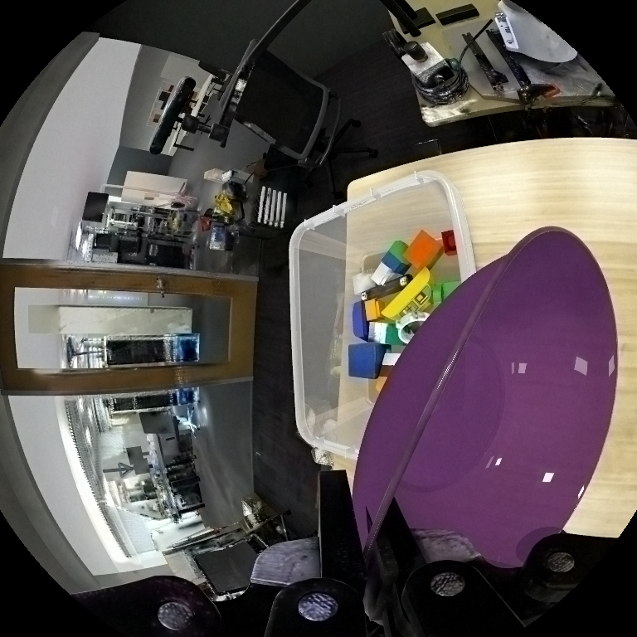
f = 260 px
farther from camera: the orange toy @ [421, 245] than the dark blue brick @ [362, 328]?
No
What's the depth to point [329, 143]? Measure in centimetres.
About 120.0 centimetres
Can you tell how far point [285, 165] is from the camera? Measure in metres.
About 1.355 metres
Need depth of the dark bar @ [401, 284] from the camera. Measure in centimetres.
About 35.7 centimetres
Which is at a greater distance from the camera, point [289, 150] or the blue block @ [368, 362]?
Point [289, 150]
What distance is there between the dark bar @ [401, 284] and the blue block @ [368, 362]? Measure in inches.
About 5.0 inches
